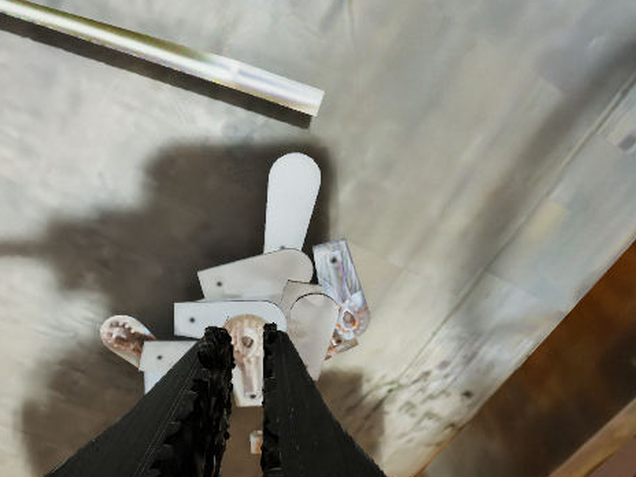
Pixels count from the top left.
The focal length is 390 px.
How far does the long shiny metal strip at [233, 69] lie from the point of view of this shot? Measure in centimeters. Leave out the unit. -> 7.4
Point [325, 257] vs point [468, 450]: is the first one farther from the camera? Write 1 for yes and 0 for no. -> 0
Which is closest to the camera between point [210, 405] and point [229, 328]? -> point [210, 405]
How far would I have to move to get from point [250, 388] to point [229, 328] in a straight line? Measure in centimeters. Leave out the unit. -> 1.8
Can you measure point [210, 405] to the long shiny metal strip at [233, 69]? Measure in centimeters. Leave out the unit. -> 6.1
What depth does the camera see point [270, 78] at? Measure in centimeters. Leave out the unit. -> 7.6
